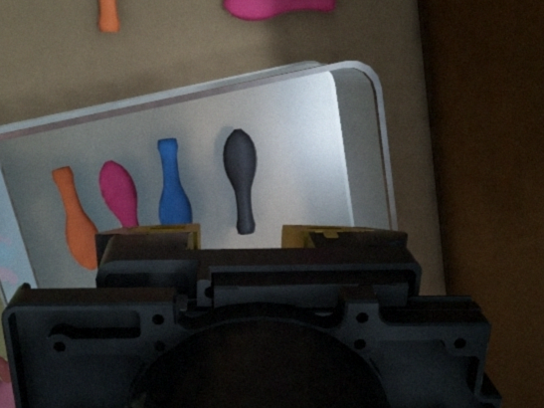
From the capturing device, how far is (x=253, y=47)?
0.256 metres

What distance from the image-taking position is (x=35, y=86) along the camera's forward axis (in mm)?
240

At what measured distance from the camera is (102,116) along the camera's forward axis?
197 mm

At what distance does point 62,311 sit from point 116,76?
0.154m

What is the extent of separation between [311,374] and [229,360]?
0.048ft

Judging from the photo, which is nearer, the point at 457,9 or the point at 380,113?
the point at 380,113

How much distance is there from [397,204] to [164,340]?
0.196 meters

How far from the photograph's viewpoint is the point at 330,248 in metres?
0.133

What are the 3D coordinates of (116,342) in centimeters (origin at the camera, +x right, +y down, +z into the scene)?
(-3.1, 2.8, 11.3)

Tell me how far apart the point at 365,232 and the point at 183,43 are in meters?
0.137

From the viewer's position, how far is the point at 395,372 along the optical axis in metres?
0.126

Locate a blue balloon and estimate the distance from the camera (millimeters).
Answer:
[167,148], 247 millimeters

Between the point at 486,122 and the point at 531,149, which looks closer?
the point at 531,149

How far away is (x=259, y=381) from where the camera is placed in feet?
0.317

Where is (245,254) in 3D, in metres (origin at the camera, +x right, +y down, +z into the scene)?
(-0.006, 0.011, 0.129)

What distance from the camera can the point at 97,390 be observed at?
122 mm

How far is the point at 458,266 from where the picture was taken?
0.293m

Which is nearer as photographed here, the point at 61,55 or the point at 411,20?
the point at 61,55
